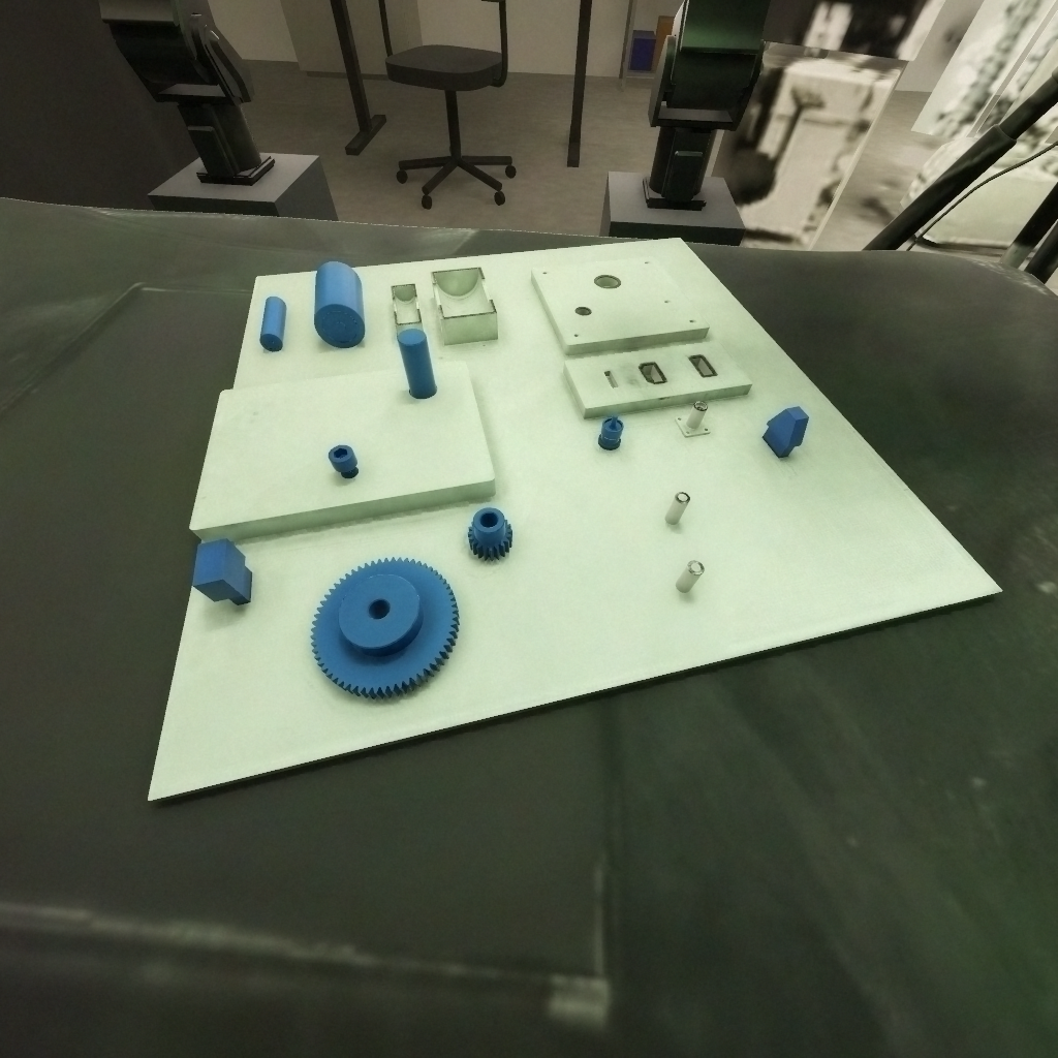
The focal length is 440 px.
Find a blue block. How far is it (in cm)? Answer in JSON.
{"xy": [786, 434], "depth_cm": 25.1}
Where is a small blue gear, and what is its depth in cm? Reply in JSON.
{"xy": [485, 532], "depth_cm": 20.5}
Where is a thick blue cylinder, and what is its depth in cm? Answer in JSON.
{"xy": [340, 304], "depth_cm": 29.0}
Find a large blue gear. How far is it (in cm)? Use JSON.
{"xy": [399, 630], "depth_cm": 17.8}
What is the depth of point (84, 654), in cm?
19.7
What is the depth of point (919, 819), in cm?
16.8
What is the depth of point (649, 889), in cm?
15.5
